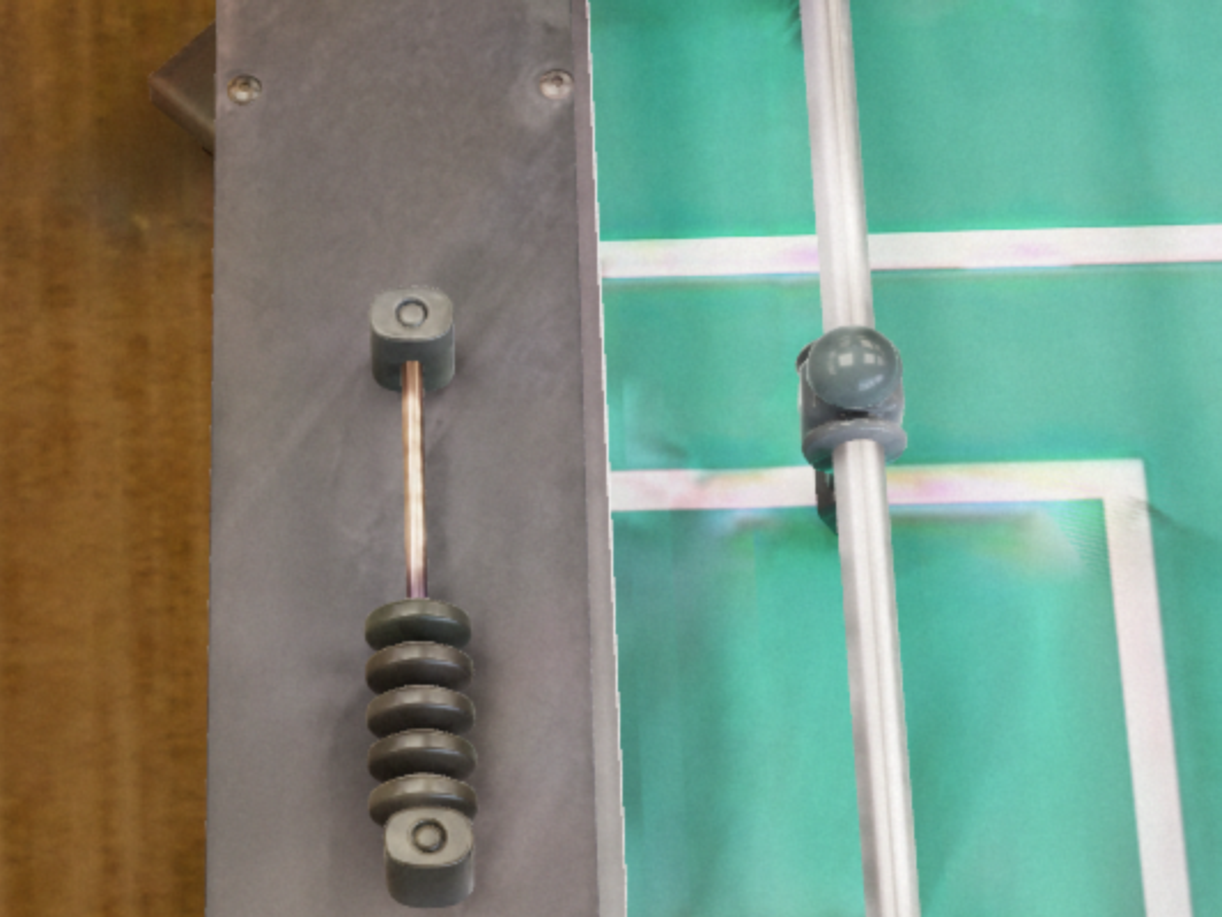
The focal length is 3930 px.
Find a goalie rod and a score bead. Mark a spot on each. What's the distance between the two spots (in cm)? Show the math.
Goalie rod: at (839, 444), depth: about 120.2 cm
Score bead: at (396, 791), depth: about 108.8 cm
Offset in the image plane: about 17.1 cm
Depth offset = 120.2 - 108.8 = 11.4 cm
Straight-line distance = sqrt(offset in the image plane^2 + depth offset^2) = sqrt(17.1^2 + 11.4^2) = 20.6 cm
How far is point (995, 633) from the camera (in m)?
1.262
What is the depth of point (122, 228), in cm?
219.6
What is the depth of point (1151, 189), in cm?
132.7
